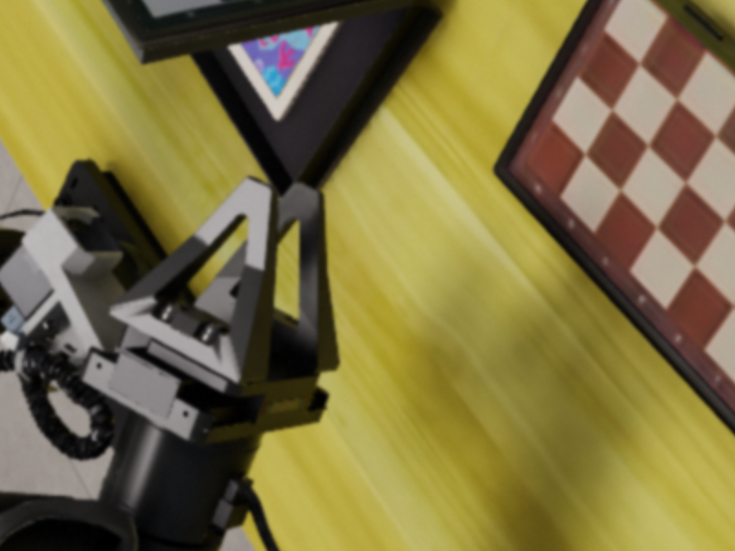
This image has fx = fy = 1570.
Input: Does the point at [669, 224] appear deeper in the image than the puzzle tray at [298, 83]?
Output: nope
Input: depth of the point at [717, 90]
[inches] Number only.
Output: 26.2
Input: For this photo, is the point at [153, 303] or the point at [537, 171] closer to the camera?
Output: point at [153, 303]
Input: how far the point at [153, 303] from the puzzle tray at [298, 83]
[inches] Number only.
Output: 11.9
Input: From where this photo was taken, how far away is the point at [730, 175] in inches? Number only.
Output: 26.1
Input: What is the distance between the point at [98, 298] and the point at [717, 90], measured point to point in inches? Number only.
Output: 11.2
Input: From where this photo was taken, how far away is the point at [120, 515] in inches? Number only.
Output: 25.4
